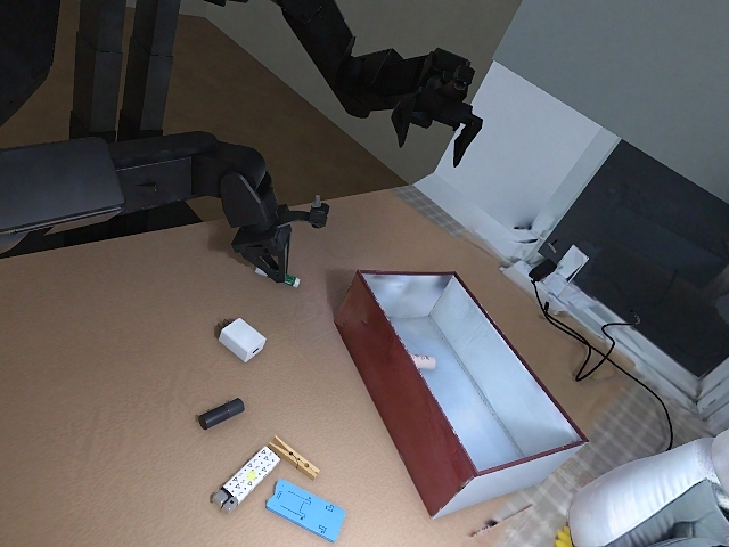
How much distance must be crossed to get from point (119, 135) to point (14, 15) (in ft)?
1.686

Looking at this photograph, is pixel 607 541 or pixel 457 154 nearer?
pixel 607 541

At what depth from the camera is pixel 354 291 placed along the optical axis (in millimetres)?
738

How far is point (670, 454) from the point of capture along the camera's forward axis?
60.0 cm

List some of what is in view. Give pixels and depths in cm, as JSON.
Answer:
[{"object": "wooden clothes peg", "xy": [285, 449], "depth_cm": 58.7}, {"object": "blue rectangular block", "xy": [305, 514], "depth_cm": 54.0}, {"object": "white patterned lighter", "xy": [237, 483], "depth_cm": 52.9}, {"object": "white charger plug", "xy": [245, 341], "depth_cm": 65.8}]

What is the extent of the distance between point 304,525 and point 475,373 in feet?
1.204

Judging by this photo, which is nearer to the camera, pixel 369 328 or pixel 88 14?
pixel 369 328

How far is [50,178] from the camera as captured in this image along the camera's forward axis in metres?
0.529

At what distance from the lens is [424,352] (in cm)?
81.4

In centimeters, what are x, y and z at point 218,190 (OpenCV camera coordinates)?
(-19.8, -11.2, 69.5)

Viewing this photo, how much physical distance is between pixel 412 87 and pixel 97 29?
557 millimetres

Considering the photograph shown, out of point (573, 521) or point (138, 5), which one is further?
point (138, 5)

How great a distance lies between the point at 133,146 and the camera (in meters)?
0.625

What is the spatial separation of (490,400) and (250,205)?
0.444m

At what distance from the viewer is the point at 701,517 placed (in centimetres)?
53.5

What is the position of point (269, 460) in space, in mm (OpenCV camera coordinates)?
(-104, 204, 563)

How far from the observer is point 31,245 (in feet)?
3.668

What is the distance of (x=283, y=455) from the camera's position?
0.581 metres
